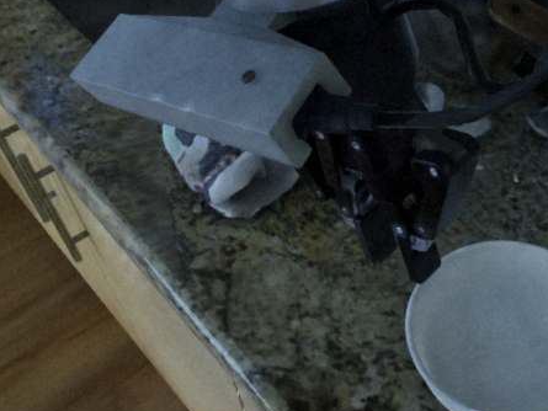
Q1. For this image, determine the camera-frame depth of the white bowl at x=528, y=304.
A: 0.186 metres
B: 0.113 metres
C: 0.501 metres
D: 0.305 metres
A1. C

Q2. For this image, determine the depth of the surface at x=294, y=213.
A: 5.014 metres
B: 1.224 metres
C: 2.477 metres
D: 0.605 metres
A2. D

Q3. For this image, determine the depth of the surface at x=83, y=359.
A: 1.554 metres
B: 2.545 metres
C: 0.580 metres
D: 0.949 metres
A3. A

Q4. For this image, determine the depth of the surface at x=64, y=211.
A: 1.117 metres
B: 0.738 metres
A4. A

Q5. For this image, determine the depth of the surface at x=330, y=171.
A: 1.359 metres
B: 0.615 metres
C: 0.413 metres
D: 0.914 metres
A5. C

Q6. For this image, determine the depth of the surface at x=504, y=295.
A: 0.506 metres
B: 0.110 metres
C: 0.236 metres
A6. A

